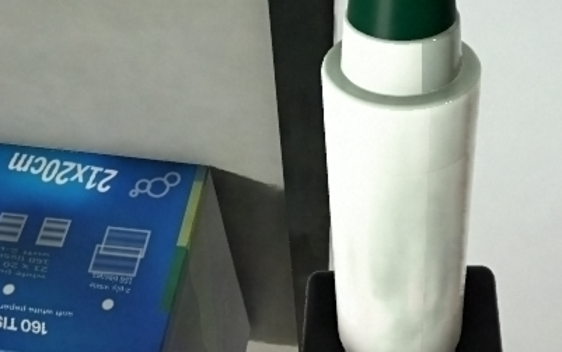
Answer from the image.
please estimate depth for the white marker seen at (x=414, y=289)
Approximately 9.0 cm.
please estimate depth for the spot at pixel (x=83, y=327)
Approximately 30.6 cm.
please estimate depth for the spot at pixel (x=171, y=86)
Approximately 29.2 cm.
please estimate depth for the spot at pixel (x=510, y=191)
Approximately 28.5 cm.
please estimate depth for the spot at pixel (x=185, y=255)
Approximately 31.9 cm.
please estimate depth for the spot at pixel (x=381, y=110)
Approximately 7.3 cm.
